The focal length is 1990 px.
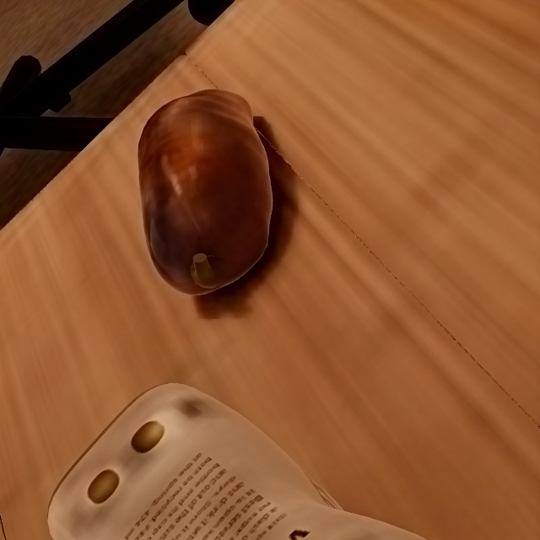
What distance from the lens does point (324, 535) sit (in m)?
0.394

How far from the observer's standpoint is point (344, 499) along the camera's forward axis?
0.520m

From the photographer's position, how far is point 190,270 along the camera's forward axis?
661 millimetres

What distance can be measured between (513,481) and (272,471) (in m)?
0.064

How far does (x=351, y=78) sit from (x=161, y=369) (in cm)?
14.0

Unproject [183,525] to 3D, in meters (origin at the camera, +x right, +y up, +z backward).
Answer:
(-0.019, -0.057, -0.441)

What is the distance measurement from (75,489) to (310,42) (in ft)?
1.122

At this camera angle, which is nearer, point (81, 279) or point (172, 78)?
point (81, 279)

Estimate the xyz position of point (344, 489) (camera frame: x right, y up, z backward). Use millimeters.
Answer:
(20, -58, -524)

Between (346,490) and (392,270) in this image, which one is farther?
(392,270)

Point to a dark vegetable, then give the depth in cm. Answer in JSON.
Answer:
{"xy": [183, 175], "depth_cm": 66.6}

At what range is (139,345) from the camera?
69.9 centimetres

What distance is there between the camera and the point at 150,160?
0.685 metres

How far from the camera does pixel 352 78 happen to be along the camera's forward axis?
2.414 feet

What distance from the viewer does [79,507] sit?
48.7cm

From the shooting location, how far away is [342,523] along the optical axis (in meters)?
0.396

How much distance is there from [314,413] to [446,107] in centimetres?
13.6

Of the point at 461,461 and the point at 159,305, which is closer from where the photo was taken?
the point at 461,461
